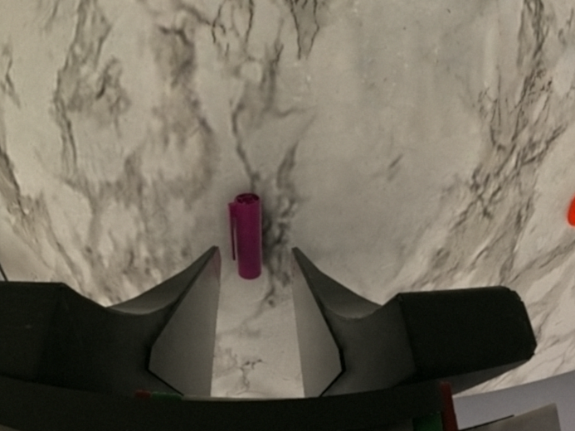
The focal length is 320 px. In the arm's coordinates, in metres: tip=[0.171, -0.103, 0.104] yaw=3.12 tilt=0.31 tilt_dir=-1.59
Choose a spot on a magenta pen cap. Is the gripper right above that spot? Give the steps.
Magenta pen cap: pixel (248, 237)
Going straight down, the gripper lands at: (261, 219)
Offset right in the image ≈ -0.006 m
Offset up in the image ≈ -0.001 m
Image right, in the arm's axes = (cos(yaw), sin(yaw)) = (cos(3.12), sin(3.12)) = (-1.000, 0.022)
Image up, in the arm's axes = (-sin(yaw), cos(yaw)) = (-0.022, -1.000)
Move = offset right × image right + offset up × image up = -0.006 × (-1.000, 0.022) + (-0.001) × (-0.022, -1.000) = (0.006, 0.001) m
Target = tip + move = (0.171, -0.103) + (0.006, 0.001) = (0.177, -0.102) m
Length of the move = √(0.006² + 0.001²) = 0.006 m
Lined up (within 0.02 m)? 0.006 < 0.02, so yes
